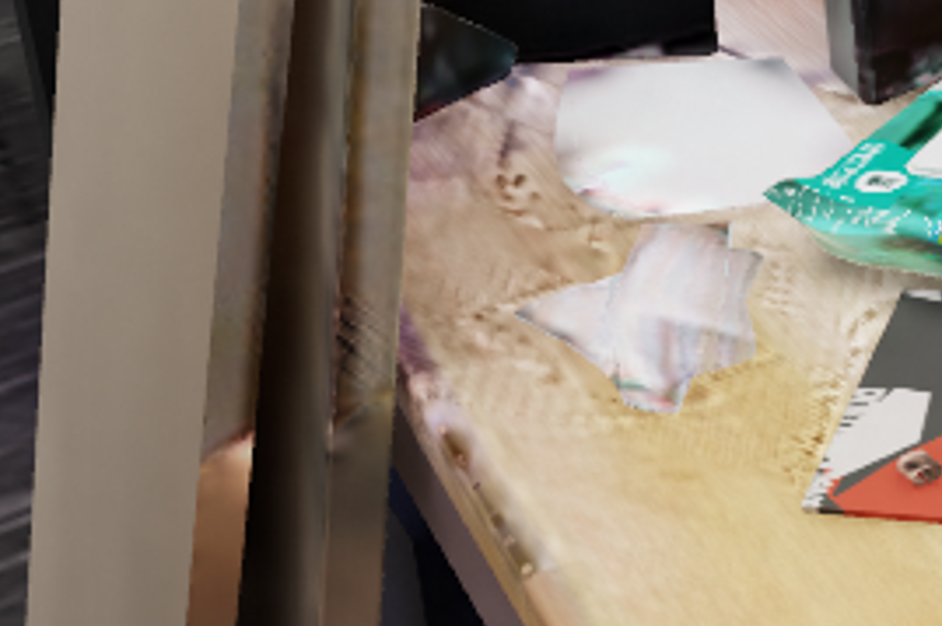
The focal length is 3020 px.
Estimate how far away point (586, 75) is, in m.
1.922
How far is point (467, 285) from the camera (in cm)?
170.6
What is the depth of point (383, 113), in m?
1.535
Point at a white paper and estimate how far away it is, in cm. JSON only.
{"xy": [660, 162], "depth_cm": 181.0}
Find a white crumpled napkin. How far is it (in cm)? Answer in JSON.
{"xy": [705, 285], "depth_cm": 167.8}
